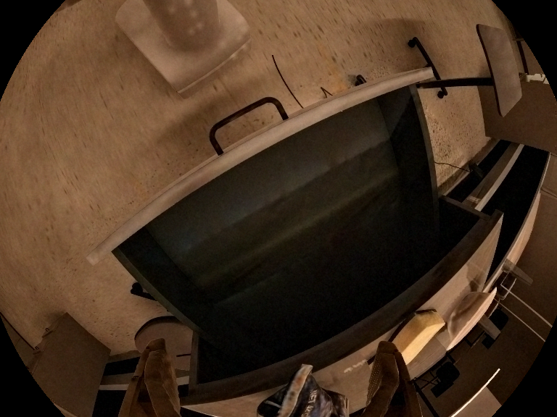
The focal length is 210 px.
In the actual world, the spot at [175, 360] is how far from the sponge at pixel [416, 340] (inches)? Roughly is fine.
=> Roughly 42 inches in a straight line.
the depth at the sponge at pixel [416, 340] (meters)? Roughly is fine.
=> The sponge at pixel [416, 340] sits about 0.17 meters away.
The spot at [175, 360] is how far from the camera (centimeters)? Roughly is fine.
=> The camera is 74 centimeters from the spot at [175, 360].
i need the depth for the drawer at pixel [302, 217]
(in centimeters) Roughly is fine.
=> It's 37 centimeters away.
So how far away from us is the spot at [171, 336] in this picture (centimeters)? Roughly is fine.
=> Close to 68 centimeters.
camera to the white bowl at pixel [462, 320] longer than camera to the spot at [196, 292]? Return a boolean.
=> False
